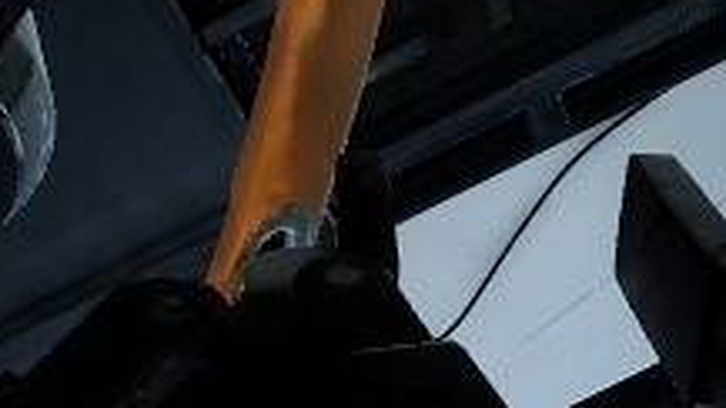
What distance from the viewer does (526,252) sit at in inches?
28.33

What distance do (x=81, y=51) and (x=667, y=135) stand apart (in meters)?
0.372

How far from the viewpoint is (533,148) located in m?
0.602

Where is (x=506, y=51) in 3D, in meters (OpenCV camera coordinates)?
(0.074, -0.078, 0.577)

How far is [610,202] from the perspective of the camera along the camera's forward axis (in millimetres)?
713

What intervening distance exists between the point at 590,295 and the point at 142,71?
40.4cm

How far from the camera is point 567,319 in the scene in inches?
31.07

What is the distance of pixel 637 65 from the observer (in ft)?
2.016

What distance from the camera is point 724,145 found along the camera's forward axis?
71.2cm

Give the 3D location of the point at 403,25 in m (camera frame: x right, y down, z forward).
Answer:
(0.021, -0.092, 0.579)

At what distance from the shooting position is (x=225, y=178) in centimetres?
55.4

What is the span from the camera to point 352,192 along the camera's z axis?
0.500 feet

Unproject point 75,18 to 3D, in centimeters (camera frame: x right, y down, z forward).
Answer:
(-11.8, -7.6, 46.2)

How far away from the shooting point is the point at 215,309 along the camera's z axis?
0.119 m
